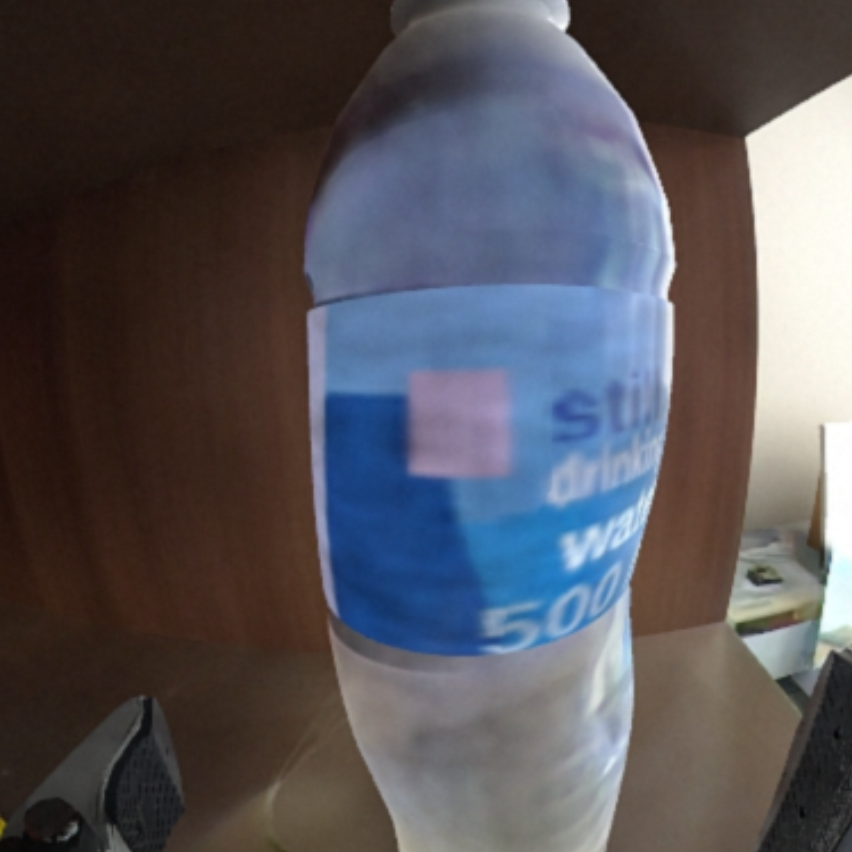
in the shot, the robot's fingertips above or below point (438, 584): below
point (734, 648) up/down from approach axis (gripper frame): down: 0.062m
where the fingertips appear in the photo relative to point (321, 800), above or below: above
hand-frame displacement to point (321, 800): left: 0.060m; down: 0.080m; forward: 0.041m
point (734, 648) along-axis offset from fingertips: 0.118m
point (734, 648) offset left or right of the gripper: right: 0.128m
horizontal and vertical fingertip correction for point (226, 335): left: 0.115m; up: 0.094m
